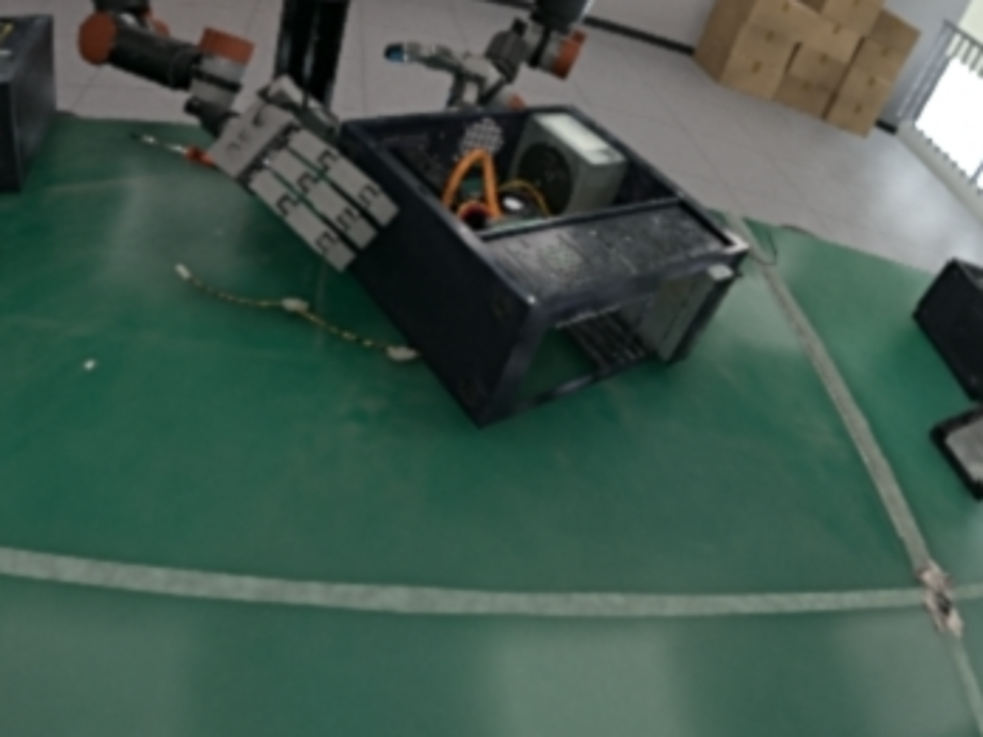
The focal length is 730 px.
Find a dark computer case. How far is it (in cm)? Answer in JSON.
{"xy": [422, 266], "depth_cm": 80.5}
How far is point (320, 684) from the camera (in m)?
0.581
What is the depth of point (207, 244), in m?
0.925
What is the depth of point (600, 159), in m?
0.966
